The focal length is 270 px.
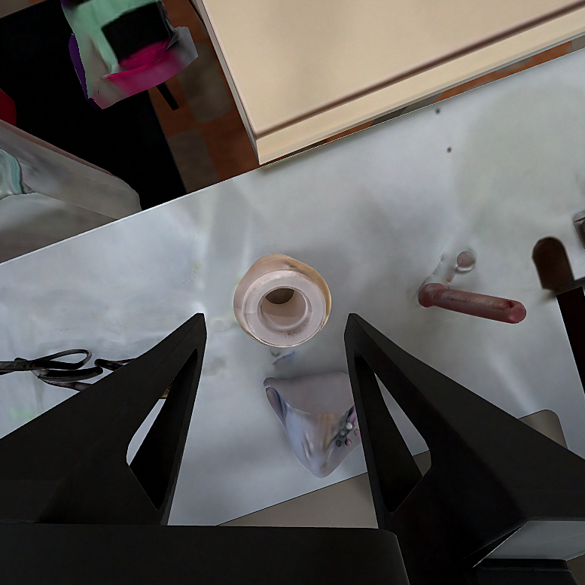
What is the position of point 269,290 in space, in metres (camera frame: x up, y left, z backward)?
(0.001, 0.009, -0.091)

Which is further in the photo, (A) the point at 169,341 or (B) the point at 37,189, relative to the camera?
(B) the point at 37,189

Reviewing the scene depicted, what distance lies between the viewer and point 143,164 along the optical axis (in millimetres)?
464

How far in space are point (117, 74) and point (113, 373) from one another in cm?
54.4

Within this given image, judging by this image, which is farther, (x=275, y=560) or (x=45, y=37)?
(x=45, y=37)

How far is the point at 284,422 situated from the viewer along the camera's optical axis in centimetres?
19.4

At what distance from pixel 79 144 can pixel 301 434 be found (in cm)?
60.3

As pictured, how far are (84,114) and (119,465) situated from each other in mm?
632

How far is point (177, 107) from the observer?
0.834 m

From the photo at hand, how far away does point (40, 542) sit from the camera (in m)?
0.036

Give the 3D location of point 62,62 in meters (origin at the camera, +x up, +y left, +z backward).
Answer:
(0.414, 0.415, -0.427)

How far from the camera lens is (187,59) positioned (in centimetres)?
43.6

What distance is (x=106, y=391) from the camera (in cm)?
6.1

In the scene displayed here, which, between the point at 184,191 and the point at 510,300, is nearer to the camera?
the point at 510,300

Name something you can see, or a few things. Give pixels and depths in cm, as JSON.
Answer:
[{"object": "black looped strip", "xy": [58, 376], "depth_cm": 15.7}, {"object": "dull red spool pin", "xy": [439, 299], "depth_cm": 19.6}, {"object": "beige thread cone", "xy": [281, 296], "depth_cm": 14.6}]

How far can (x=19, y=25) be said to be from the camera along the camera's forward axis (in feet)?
1.349

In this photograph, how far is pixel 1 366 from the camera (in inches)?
6.02

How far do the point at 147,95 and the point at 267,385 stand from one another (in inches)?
21.76
